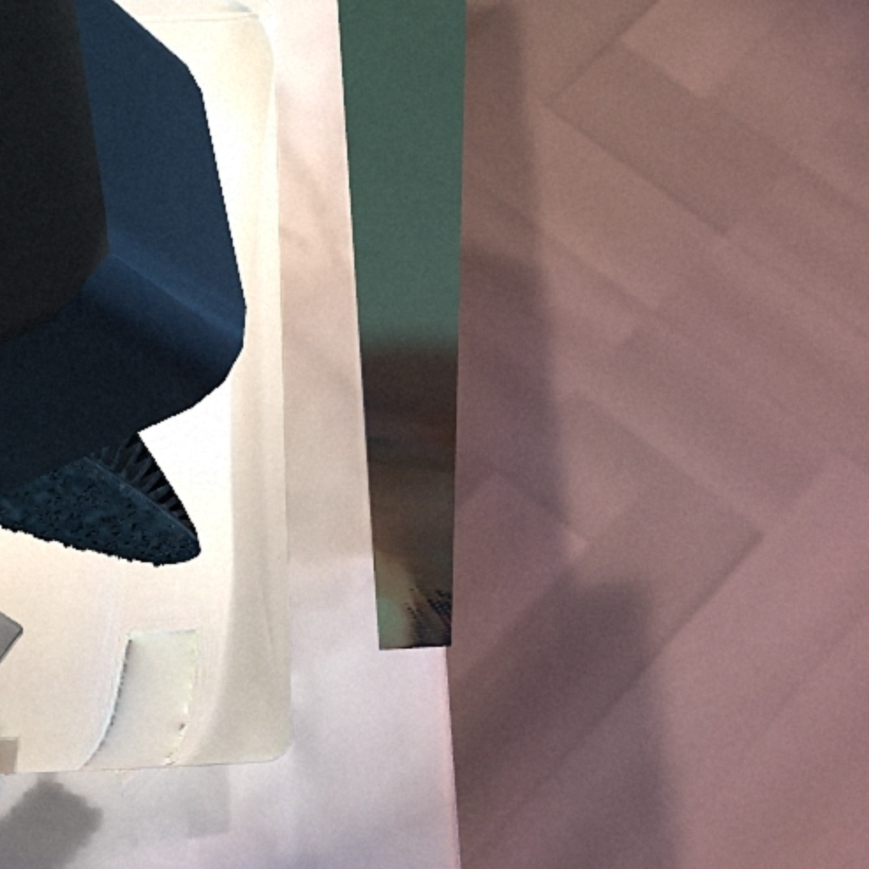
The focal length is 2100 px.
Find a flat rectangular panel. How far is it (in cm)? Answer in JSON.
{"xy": [409, 60], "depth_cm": 56.0}
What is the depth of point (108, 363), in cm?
21.9
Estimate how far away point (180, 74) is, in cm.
24.0
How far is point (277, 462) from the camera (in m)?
1.333
